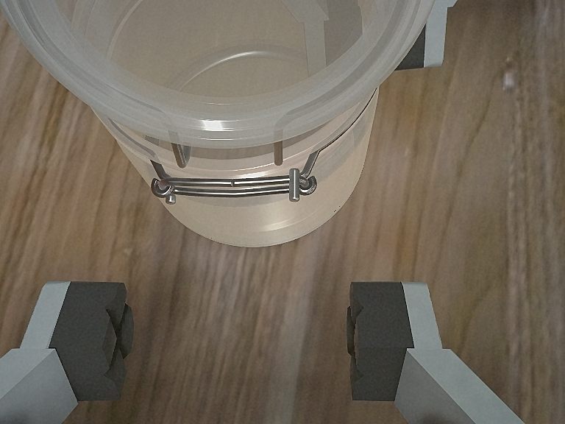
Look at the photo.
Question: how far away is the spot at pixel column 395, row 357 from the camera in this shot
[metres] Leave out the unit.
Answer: 0.109

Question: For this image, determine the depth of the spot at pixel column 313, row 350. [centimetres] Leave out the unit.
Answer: 24.7

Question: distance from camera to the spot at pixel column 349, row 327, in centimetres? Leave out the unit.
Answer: 12.4

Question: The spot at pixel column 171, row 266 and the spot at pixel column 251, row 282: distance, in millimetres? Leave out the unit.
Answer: 35

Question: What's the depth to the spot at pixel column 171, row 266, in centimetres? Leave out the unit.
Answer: 25.8

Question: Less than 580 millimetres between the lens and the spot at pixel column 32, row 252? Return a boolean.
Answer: true

